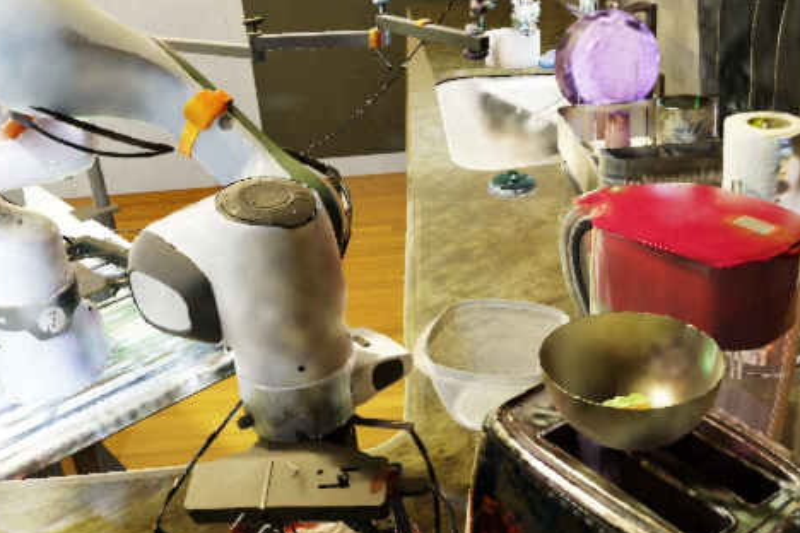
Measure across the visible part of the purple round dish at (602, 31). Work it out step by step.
Actual size ≈ 18.6 cm
Edge pixels: (554, 60), (658, 52)
Size in the image = √((658 − 554)² + (60 − 52)²) = 104 px
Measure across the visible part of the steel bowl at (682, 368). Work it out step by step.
Actual size ≈ 12.3 cm
Edge pixels: (544, 380), (721, 380)
Size in the image = 721 − 544 = 177 px
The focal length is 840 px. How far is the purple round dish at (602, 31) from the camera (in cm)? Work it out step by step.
Distance = focal length × actual size / size in the image = 840 × 18.6 / 104 = 150.2 cm
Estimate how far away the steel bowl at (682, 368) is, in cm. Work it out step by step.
Distance = focal length × actual size / size in the image = 840 × 12.3 / 177 = 58.4 cm
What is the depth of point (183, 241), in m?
0.590
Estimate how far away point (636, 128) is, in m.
1.513
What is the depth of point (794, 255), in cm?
68.5
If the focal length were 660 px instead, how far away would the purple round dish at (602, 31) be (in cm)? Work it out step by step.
Distance = focal length × actual size / size in the image = 660 × 18.6 / 104 = 118.0 cm
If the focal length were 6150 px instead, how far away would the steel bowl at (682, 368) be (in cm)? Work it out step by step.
Distance = focal length × actual size / size in the image = 6150 × 12.3 / 177 = 427.4 cm
